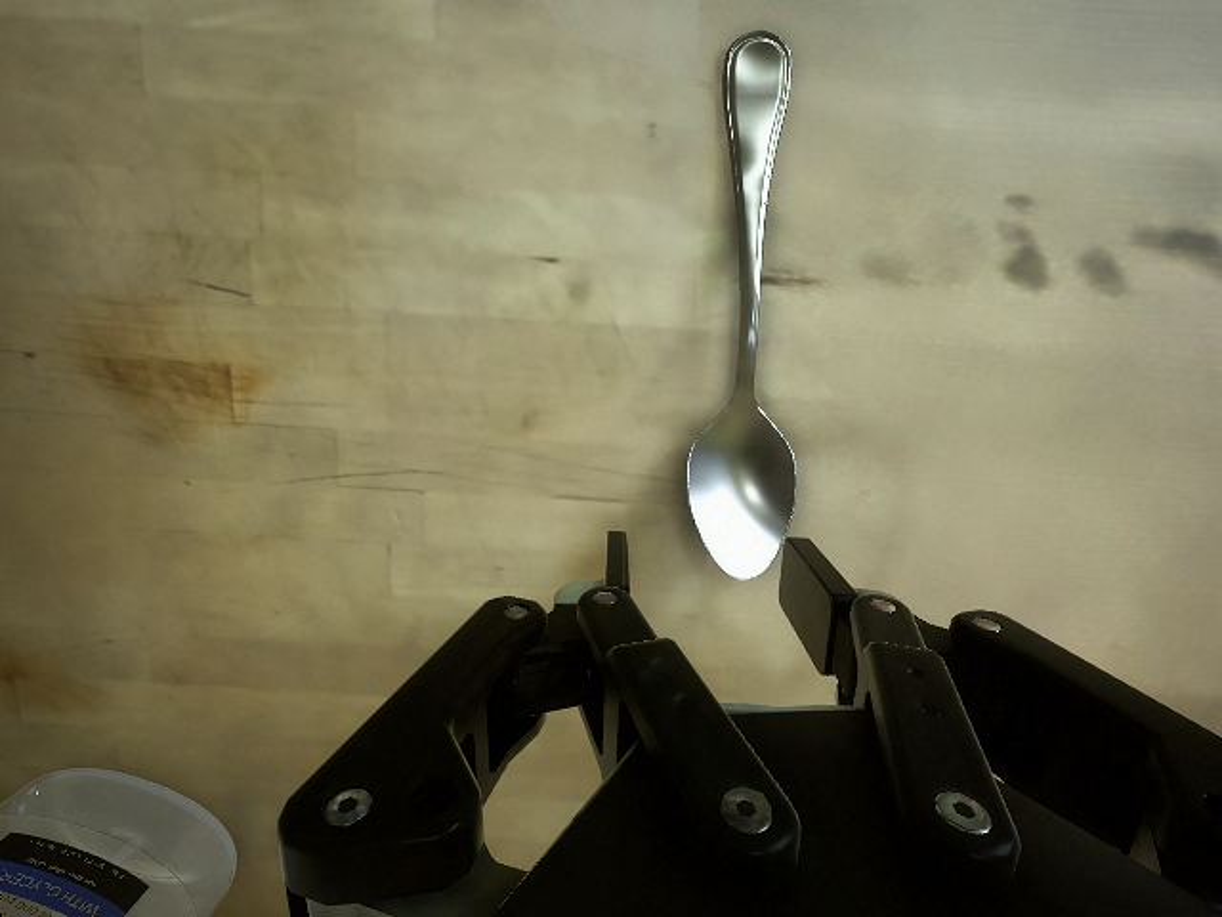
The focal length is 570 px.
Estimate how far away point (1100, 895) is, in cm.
6.5
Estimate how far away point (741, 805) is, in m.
0.066
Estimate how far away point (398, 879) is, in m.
0.066
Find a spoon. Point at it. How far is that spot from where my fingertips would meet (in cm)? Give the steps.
Where the fingertips would meet: at (704, 559), depth: about 16.9 cm
Spoon: at (760, 495), depth: about 21.9 cm
Forward = object depth - fingertip depth = 21.9 - 16.9 = 5.0 cm
Right of the fingertips: about 3.0 cm
Down from the fingertips: about -1.6 cm
Distance = sqrt(forward^2 + right^2 + down^2) = sqrt(5.0^2 + 3.0^2 + (-1.6)^2) = 6.0 cm
